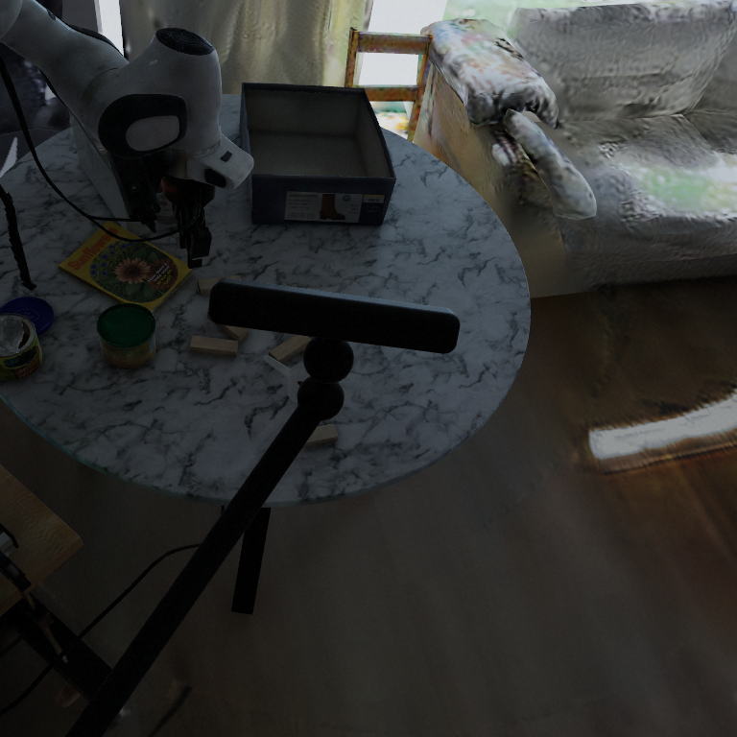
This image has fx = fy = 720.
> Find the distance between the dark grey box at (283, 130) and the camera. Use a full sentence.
The camera sees the dark grey box at (283, 130) at a depth of 158.3 centimeters.
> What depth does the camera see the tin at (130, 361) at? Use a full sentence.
The camera is separated from the tin at (130, 361) by 112.4 centimeters.
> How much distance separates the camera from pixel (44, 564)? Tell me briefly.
The image puts pixel (44, 564) at a depth of 96.1 centimeters.
